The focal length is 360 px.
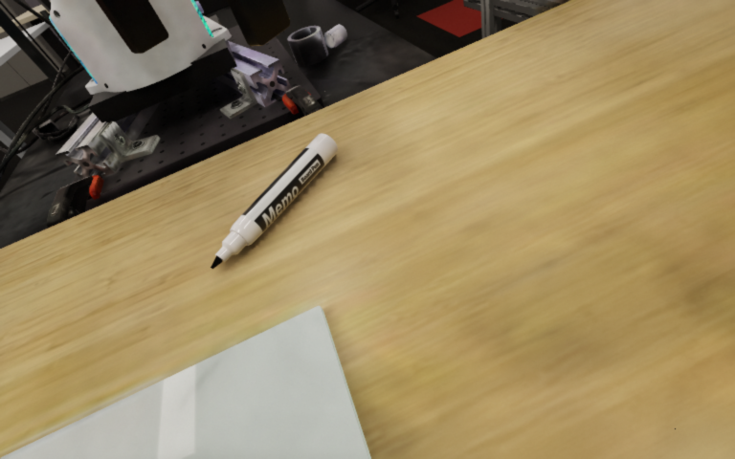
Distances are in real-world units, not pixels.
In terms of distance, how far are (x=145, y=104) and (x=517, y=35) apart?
408mm

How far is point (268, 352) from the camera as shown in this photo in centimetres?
16.2

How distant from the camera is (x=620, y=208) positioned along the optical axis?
0.550 ft

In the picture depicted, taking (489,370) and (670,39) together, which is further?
(670,39)

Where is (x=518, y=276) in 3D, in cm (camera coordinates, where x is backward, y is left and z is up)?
(-15.8, -6.6, -2.1)

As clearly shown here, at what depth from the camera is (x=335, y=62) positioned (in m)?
0.51

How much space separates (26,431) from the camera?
17.2 cm

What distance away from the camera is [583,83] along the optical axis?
24.0 centimetres

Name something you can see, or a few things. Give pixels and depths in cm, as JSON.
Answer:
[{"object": "marker", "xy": [296, 171], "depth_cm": 23.2}]

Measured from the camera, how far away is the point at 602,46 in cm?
26.4

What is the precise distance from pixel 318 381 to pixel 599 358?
10.5 centimetres

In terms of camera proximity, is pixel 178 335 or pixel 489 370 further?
pixel 178 335

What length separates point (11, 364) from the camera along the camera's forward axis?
0.21 meters

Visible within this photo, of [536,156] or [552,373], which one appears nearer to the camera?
[552,373]

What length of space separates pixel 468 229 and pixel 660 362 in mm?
90

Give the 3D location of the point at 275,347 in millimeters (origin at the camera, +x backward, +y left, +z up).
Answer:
(-163, 42, -53)

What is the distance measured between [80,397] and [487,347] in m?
0.20

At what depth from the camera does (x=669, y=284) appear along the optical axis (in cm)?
13.9
